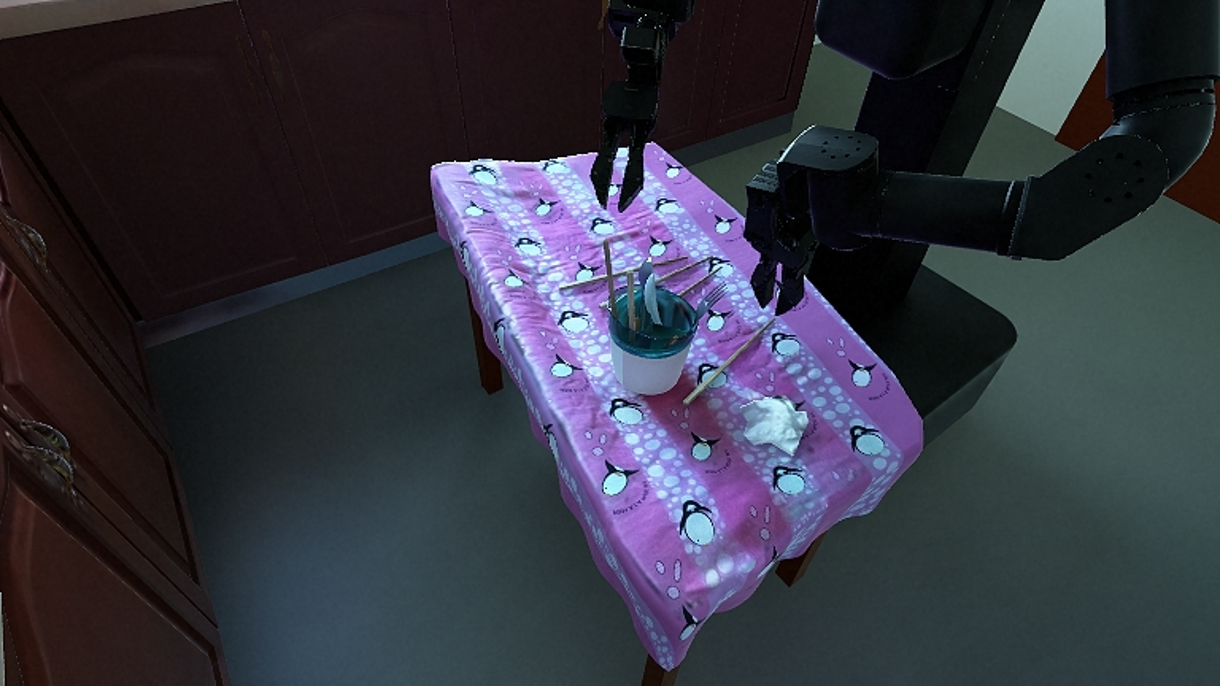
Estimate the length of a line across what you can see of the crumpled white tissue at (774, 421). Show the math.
Real span ≈ 8.9 cm
Endpoints: (742, 412), (804, 430)
Apparent span = √((804 - 742)² + (430 - 412)²) = 65 px
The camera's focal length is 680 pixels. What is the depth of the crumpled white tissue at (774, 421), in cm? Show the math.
Distance = focal length · real span / apparent span = 680 · 8.9 / 65 = 93.1 cm
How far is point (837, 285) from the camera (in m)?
1.383
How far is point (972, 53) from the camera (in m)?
0.945
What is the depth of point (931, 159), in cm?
112.3
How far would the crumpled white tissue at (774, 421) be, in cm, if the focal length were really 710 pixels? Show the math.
Distance = focal length · real span / apparent span = 710 · 8.9 / 65 = 97.2 cm
